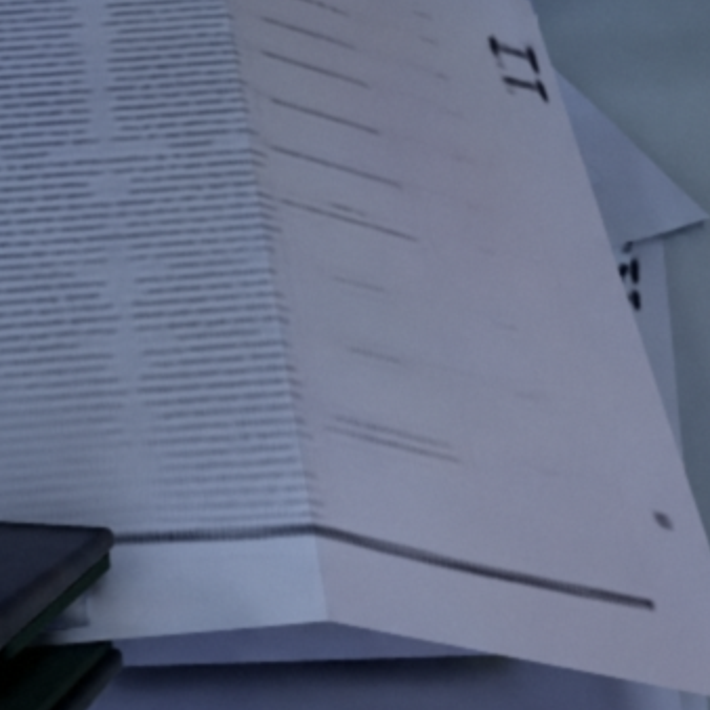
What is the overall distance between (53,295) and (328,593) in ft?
0.29

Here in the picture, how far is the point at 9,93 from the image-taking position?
0.46 m

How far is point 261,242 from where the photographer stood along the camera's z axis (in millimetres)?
429

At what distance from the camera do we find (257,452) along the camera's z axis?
39.1cm

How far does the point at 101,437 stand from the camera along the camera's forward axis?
392 millimetres

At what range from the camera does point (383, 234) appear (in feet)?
1.48

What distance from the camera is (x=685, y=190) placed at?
2.030 feet

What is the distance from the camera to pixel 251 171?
44.3 cm

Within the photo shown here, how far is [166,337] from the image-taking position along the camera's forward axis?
410 millimetres

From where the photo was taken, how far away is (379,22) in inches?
20.00

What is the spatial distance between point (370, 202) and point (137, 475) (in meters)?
0.10

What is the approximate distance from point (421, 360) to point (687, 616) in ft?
0.24

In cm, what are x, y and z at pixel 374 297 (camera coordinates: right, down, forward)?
(0.4, -1.2, 43.5)

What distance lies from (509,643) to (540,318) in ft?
0.31

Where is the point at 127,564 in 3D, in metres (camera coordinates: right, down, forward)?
(-0.040, 0.036, 0.371)

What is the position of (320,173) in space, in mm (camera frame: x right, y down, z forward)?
(-7, -39, 455)
